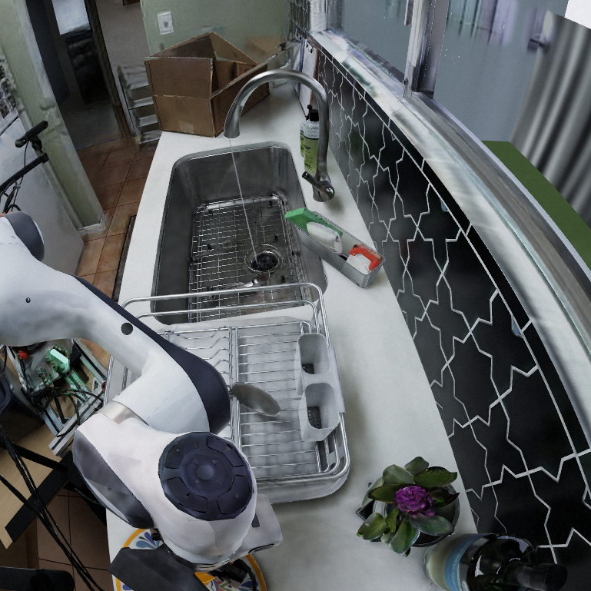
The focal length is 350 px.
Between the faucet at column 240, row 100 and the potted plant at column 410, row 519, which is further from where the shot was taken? the faucet
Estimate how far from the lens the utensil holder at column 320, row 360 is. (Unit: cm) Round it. 57 centimetres
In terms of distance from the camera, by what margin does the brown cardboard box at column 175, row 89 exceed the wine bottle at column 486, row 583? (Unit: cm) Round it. 84 centimetres
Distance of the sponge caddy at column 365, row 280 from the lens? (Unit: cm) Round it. 73 centimetres
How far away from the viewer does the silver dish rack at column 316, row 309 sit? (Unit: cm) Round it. 63 centimetres
